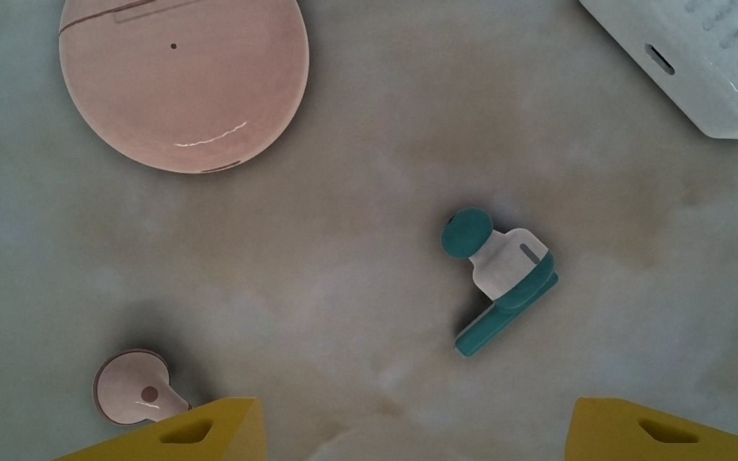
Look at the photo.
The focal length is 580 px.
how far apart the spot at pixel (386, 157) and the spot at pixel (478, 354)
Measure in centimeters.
5.1 centimeters
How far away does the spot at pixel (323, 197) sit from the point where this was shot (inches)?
5.3 inches
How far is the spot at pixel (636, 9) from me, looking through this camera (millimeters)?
117 millimeters
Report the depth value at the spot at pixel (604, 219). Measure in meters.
0.136 meters
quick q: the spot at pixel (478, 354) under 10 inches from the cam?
Yes
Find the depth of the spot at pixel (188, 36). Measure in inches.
4.4 inches
